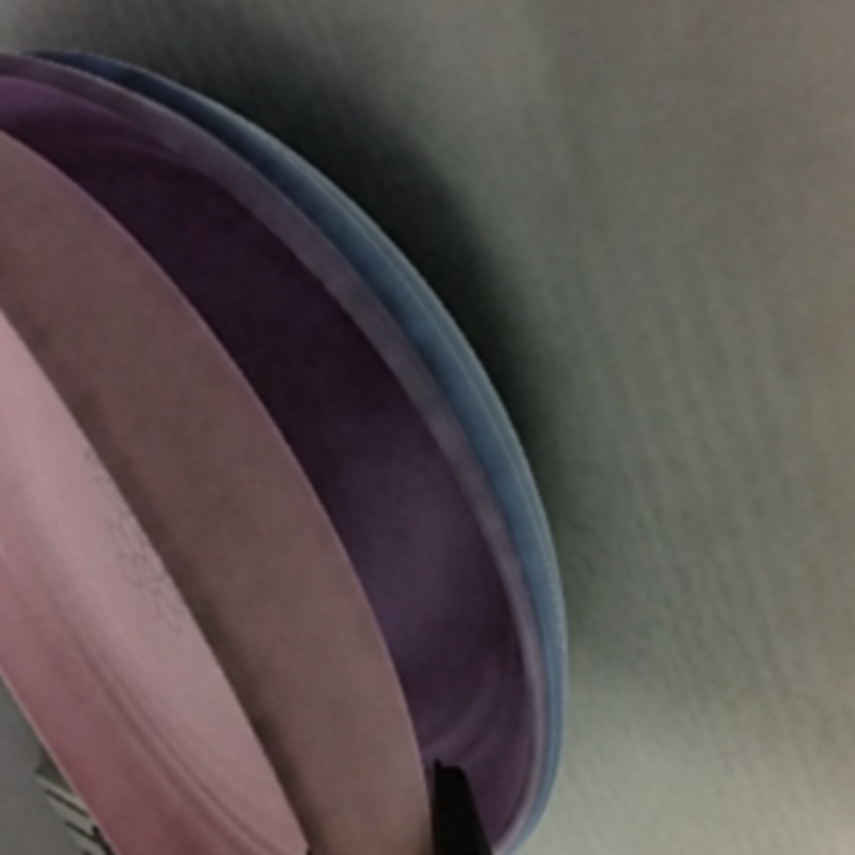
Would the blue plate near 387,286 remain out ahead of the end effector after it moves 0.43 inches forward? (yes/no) Yes.
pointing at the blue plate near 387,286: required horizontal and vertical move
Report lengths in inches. Left by 0.1 inches, then up by 3.0 inches.
